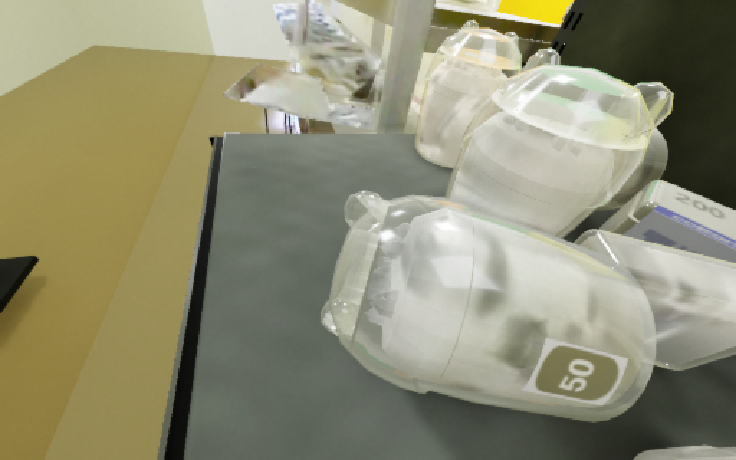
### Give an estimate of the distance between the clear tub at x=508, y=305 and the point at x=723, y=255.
15.4 cm.

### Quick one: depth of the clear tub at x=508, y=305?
6.9 cm.

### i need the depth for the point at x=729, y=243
12.6 cm.

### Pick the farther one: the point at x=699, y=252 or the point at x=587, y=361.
The point at x=699, y=252.

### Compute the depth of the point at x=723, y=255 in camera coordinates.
12.8 cm.

